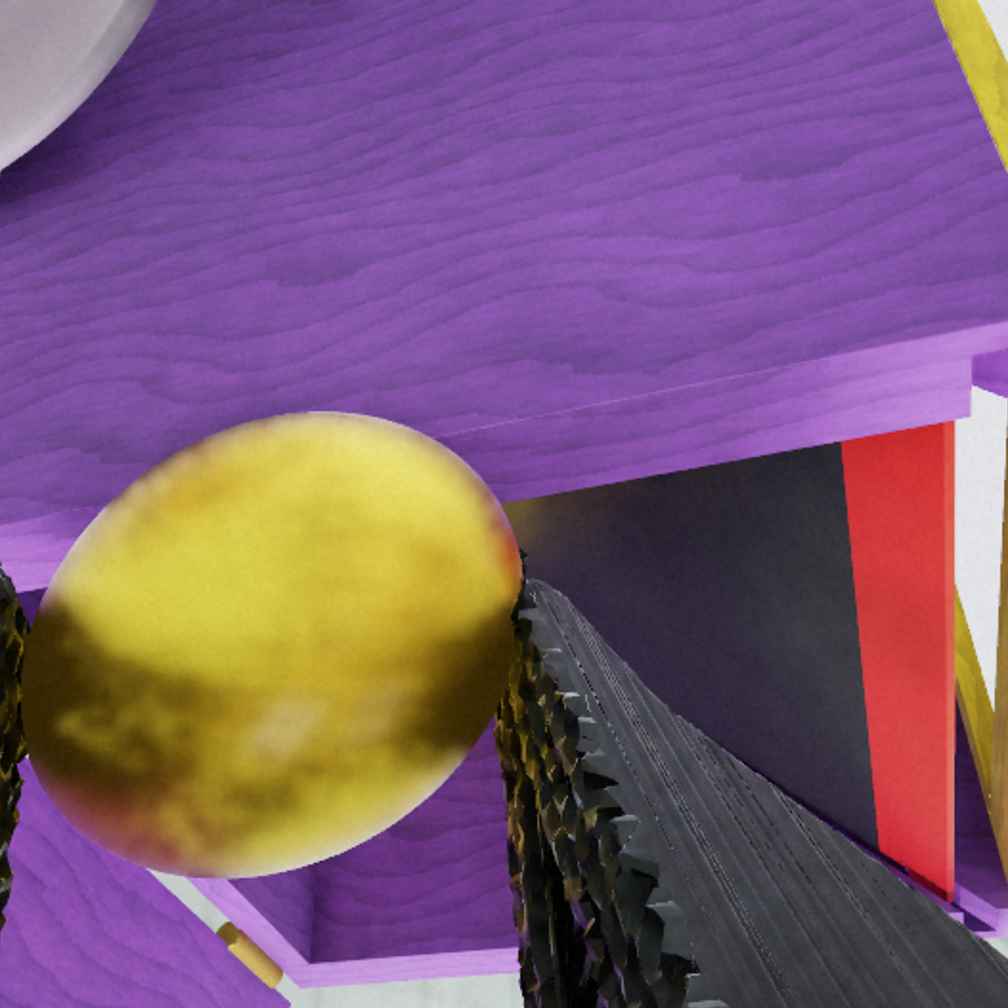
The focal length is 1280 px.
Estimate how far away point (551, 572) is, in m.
0.289
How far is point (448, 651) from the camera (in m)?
0.113
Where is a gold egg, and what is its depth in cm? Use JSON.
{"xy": [205, 614], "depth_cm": 11.1}
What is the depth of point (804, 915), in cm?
7.3
